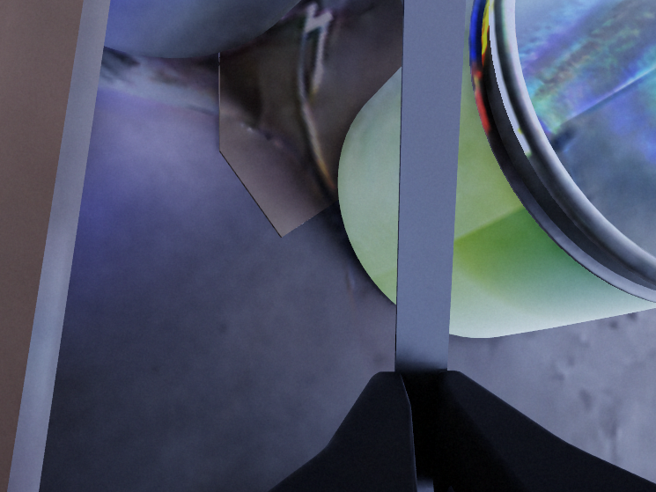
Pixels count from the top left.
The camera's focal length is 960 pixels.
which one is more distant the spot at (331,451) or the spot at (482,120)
spot at (482,120)
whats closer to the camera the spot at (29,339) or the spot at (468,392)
spot at (468,392)
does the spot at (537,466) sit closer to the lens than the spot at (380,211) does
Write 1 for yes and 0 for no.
1
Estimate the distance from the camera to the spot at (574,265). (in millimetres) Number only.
540
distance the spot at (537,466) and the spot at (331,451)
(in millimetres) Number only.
17
